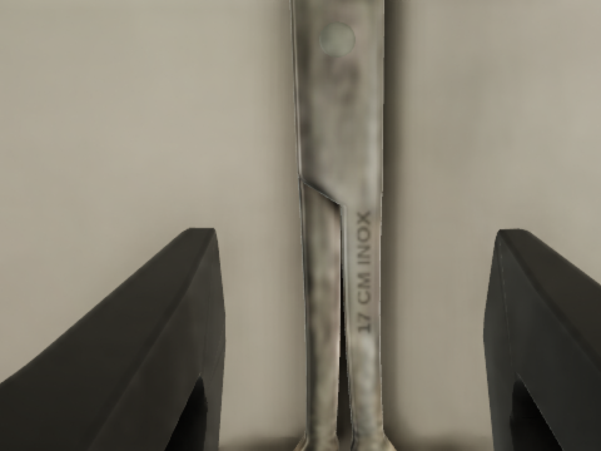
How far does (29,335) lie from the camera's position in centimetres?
13.6

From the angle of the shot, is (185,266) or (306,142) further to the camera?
(306,142)

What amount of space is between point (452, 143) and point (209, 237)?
49mm

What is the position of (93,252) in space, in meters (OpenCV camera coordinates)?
(-0.030, 0.004, 0.129)

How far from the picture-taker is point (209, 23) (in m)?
0.113

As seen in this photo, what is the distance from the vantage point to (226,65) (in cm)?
11.5

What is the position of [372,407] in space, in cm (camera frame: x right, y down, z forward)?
(1.1, 2.8, 13.3)

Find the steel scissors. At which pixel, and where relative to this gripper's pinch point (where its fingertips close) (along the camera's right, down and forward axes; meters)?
(327, 138), offset (-0.002, -0.017, 0.024)

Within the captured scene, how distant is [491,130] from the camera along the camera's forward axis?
117 millimetres

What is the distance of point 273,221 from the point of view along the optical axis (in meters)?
0.125

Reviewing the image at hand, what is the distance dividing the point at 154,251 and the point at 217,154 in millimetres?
18

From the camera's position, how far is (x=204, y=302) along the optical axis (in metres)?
0.077

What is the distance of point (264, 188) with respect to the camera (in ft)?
0.403

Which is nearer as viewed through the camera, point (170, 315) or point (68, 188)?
point (170, 315)

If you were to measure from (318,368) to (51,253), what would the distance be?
43 mm

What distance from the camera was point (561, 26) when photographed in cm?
11.1

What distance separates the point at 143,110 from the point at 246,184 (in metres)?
0.017

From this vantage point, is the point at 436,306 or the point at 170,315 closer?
the point at 170,315
